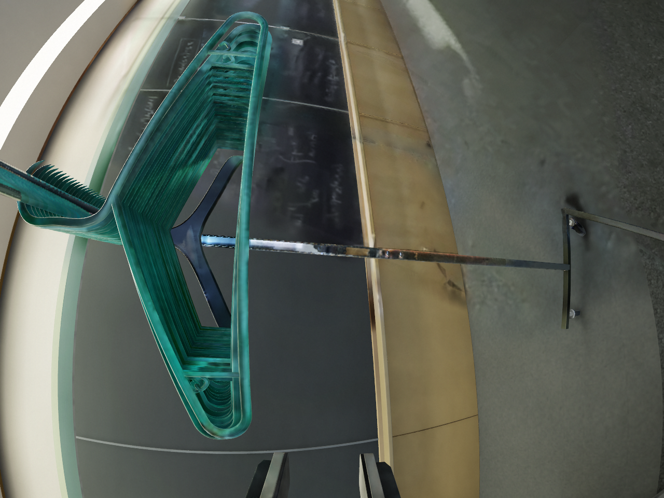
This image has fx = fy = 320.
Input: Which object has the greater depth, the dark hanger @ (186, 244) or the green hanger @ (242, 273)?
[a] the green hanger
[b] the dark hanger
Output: b
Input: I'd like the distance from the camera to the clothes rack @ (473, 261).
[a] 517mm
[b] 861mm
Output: b
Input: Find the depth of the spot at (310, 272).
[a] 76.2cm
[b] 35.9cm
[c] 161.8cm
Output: c
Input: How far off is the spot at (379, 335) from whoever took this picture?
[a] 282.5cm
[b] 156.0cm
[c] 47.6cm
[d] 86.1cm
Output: b
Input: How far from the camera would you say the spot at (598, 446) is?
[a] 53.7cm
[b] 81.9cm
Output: b
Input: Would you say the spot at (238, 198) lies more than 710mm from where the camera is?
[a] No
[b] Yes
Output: b
